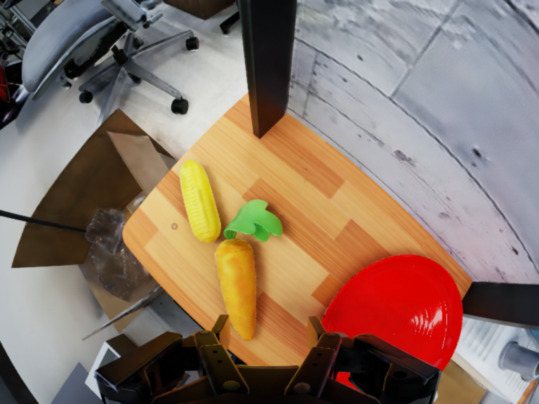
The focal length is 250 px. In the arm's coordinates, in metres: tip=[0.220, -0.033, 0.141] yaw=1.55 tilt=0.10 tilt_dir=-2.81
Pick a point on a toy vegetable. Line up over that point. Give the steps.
Toy vegetable: pixel (238, 263)
Where the gripper would land: (271, 304)
Gap right in the picture ≈ -0.028 m
Gap up in the picture ≈ 0.046 m
Picture right, in the arm's axes = (cos(yaw), sin(yaw)) = (cos(1.55), sin(1.55)) = (0.021, 1.000)
Picture up, in the arm's axes = (-sin(yaw), cos(yaw)) = (-1.000, 0.021)
Move = gap right · picture right + gap up · picture up = -0.028 · (0.021, 1.000) + 0.046 · (-1.000, 0.021) = (-0.047, -0.027) m
New position = tip + move = (0.220, -0.033) + (-0.047, -0.027) = (0.173, -0.060) m
Length of the move = √((-0.047)² + (-0.027)²) = 0.054 m
Lined up before the move (within 0.02 m)? 0.054 ≥ 0.02, so no
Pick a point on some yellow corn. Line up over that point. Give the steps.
Yellow corn: pixel (202, 217)
Where the gripper would land: (271, 304)
Gap right in the picture ≈ -0.065 m
Gap up in the picture ≈ 0.089 m
Picture right, in the arm's axes = (cos(yaw), sin(yaw)) = (cos(1.55), sin(1.55)) = (0.021, 1.000)
Picture up, in the arm's axes = (-sin(yaw), cos(yaw)) = (-1.000, 0.021)
Move = gap right · picture right + gap up · picture up = -0.065 · (0.021, 1.000) + 0.089 · (-1.000, 0.021) = (-0.090, -0.063) m
New position = tip + move = (0.220, -0.033) + (-0.090, -0.063) = (0.130, -0.096) m
Length of the move = √((-0.090)² + (-0.063)²) = 0.110 m
Lined up before the move (within 0.02 m)? 0.110 ≥ 0.02, so no
